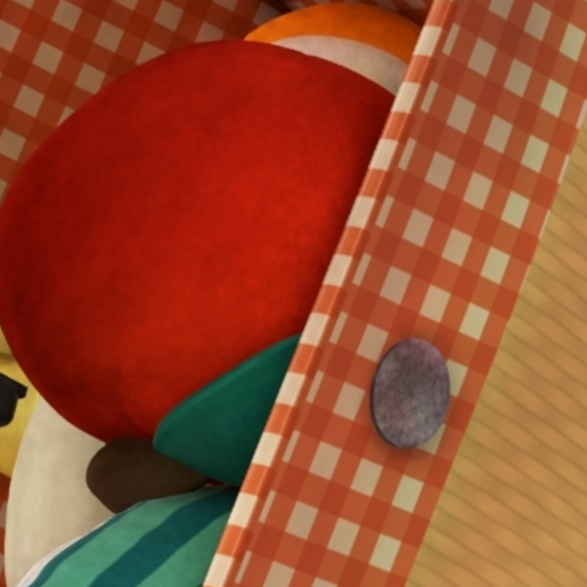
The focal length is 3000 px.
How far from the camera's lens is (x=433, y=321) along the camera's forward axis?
0.504m

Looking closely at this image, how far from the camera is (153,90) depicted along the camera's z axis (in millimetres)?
502

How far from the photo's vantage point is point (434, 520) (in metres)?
0.510

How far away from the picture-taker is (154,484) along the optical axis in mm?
522

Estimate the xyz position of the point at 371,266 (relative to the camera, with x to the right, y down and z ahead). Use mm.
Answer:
(13, -4, 490)

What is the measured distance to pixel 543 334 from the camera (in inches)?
20.75

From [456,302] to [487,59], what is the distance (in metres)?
0.041

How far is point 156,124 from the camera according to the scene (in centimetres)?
49.6

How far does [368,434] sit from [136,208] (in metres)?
0.053

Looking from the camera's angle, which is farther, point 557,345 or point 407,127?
point 557,345

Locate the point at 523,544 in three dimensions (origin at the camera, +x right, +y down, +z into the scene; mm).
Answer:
(40, 44, 528)

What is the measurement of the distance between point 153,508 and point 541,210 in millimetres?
85

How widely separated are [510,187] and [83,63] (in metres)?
0.165

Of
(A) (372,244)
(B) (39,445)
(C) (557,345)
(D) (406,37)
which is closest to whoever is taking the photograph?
(A) (372,244)

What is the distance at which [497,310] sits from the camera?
1.696 feet

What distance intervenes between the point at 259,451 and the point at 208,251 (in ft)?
0.112

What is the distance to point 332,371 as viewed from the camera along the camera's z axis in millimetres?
486

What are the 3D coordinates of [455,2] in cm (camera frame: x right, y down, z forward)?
(2.7, -4.8, 50.0)

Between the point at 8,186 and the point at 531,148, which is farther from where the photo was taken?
the point at 8,186

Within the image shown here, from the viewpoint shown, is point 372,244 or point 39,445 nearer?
point 372,244

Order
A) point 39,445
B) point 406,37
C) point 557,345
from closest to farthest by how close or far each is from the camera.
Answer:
1. point 557,345
2. point 39,445
3. point 406,37

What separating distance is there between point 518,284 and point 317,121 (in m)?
0.050

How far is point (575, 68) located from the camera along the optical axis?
52.8cm
